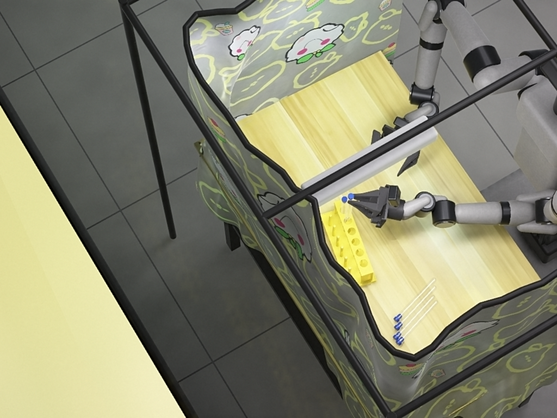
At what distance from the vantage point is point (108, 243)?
5115mm

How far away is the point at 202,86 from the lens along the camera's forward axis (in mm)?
3606

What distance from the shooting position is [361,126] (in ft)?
14.582

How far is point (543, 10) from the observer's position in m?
5.409

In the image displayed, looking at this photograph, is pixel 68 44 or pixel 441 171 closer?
pixel 441 171

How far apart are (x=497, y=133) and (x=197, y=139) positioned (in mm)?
996

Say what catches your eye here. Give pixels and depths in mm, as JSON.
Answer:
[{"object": "clear test tube", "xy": [405, 336], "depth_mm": 4200}]

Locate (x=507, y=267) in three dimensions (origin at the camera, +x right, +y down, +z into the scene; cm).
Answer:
(62.2, 15.9, 428.4)

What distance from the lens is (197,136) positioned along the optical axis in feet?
17.227

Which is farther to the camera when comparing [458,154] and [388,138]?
[458,154]

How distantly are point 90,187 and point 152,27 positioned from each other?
0.620 meters

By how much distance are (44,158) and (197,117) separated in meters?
1.762

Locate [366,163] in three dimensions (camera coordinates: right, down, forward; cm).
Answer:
(19.6, -10.3, 352.9)

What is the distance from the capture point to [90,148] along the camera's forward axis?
524.1cm

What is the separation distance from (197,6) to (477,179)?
1.140 meters

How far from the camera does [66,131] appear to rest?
17.272 ft

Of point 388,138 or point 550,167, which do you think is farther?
point 550,167

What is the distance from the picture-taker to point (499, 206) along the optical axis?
162.85 inches
